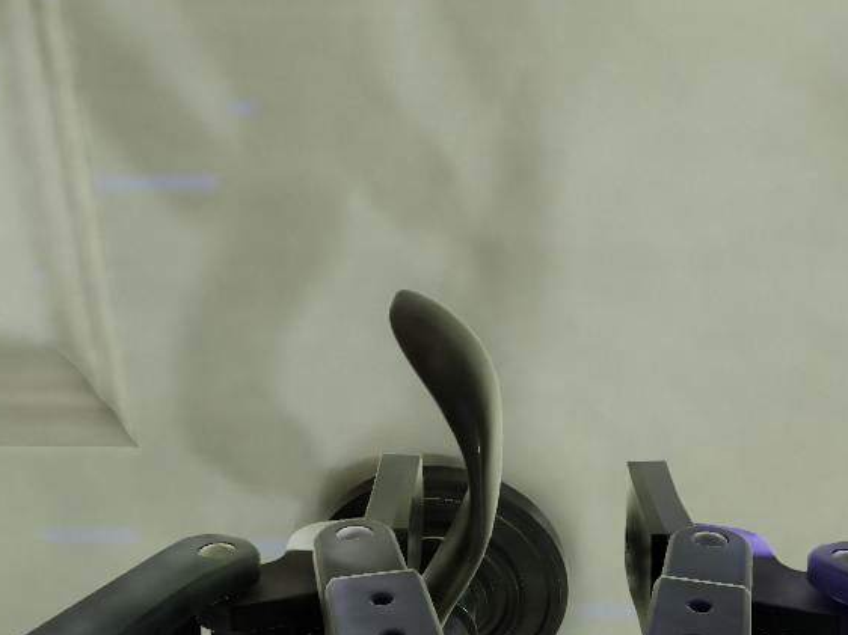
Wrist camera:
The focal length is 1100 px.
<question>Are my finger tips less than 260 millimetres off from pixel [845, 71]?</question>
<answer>yes</answer>
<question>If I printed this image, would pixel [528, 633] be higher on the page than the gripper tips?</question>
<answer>no</answer>
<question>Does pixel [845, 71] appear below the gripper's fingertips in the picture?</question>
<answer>no</answer>
